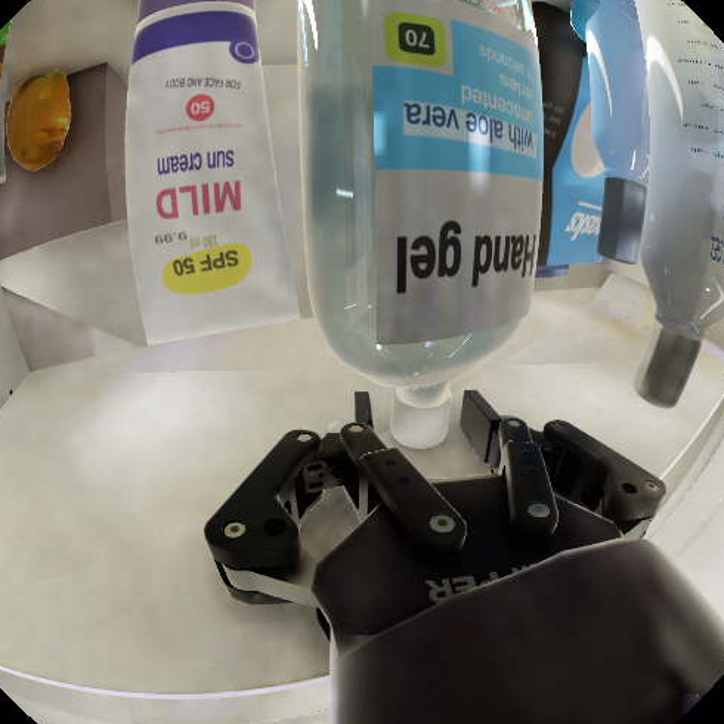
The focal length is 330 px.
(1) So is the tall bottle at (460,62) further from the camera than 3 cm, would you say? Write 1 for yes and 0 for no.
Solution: 1
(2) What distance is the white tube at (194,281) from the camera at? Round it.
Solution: 13 cm
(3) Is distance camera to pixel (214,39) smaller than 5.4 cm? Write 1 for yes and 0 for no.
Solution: 0
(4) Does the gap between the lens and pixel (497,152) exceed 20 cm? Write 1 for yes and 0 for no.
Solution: 0
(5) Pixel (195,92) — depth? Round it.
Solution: 9 cm
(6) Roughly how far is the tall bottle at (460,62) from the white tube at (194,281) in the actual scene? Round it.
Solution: 13 cm
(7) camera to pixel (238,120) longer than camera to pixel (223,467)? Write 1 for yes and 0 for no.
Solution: 0
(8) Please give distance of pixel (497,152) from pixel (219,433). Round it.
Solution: 18 cm
